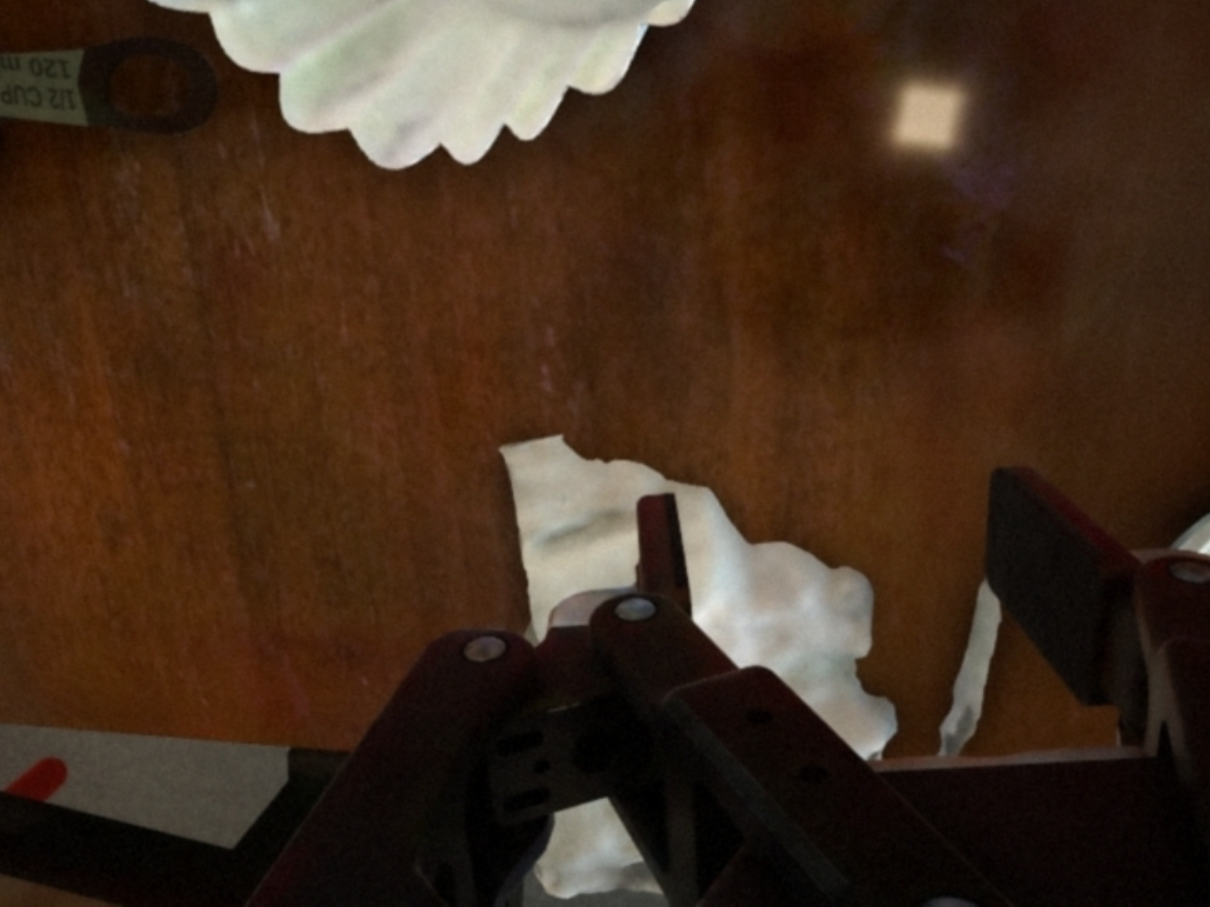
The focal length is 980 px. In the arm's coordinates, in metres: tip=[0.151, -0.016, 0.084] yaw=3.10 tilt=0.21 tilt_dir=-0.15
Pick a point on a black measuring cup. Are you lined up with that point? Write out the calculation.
Black measuring cup: pixel (34, 77)
Spot straight below the gripper: (828, 383)
Offset right in the image ≈ -0.179 m
Offset up in the image ≈ 0.087 m
Image right, in the arm's axes = (cos(yaw), sin(yaw)) = (cos(3.10), sin(3.10)) = (-0.999, 0.042)
Image up, in the arm's axes = (-sin(yaw), cos(yaw)) = (-0.042, -0.999)
Move = offset right × image right + offset up × image up = -0.179 × (-0.999, 0.042) + 0.087 × (-0.042, -0.999) = (0.175, -0.094) m
New position = tip + move = (0.151, -0.016) + (0.175, -0.094) = (0.326, -0.110) m
Distance to move = √(0.175² + (-0.094)²) = 0.199 m
Lined up (within 0.02 m)? 0.199 ≥ 0.02, so no
